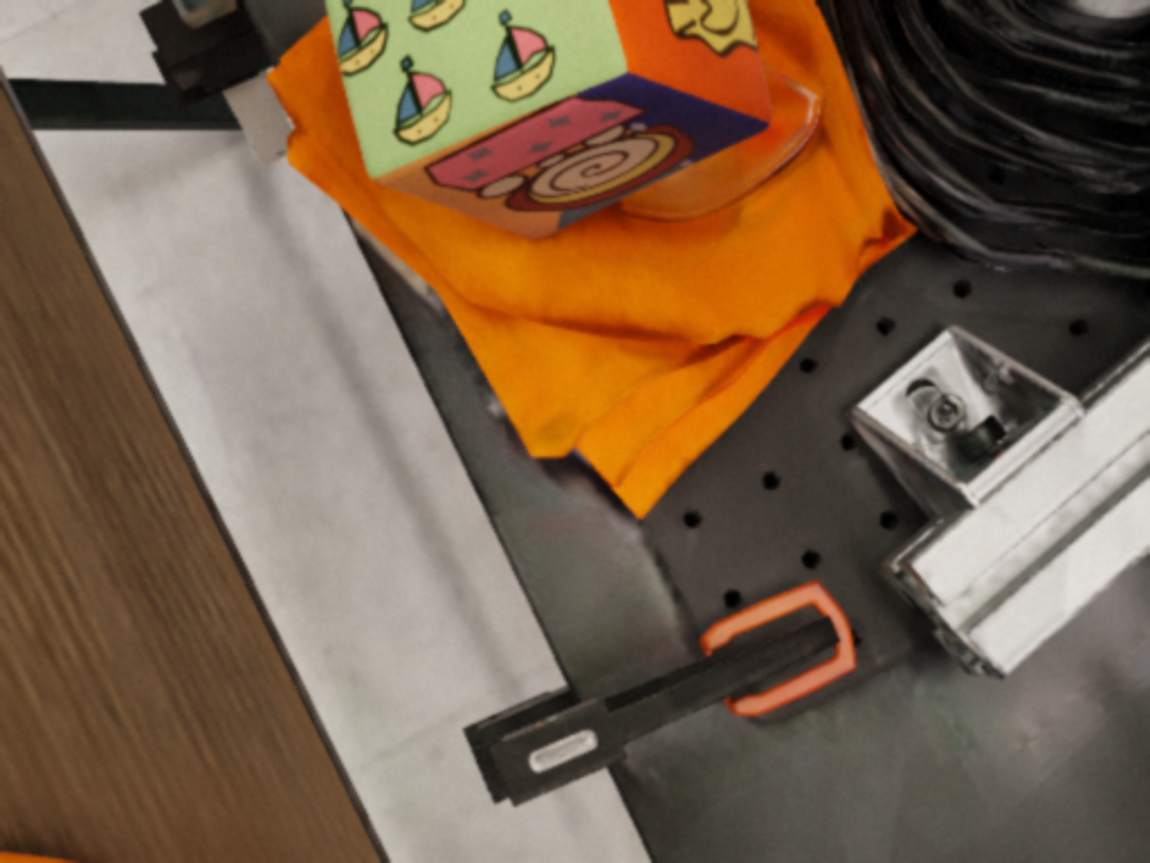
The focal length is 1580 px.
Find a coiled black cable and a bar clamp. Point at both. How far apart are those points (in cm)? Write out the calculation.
Coiled black cable: pixel (861, 43), depth ≈ 43.9 cm
Bar clamp: pixel (796, 655), depth ≈ 42.9 cm
Difference in the image plane ≈ 16.9 cm
Depth difference = 43.9 - 42.9 = 1.0 cm
Total distance = √(difference in the image plane² + depth difference²) = √(16.9² + 1.0²) = 16.9 cm
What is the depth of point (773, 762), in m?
0.456
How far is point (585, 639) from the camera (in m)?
0.458
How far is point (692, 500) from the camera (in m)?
0.453
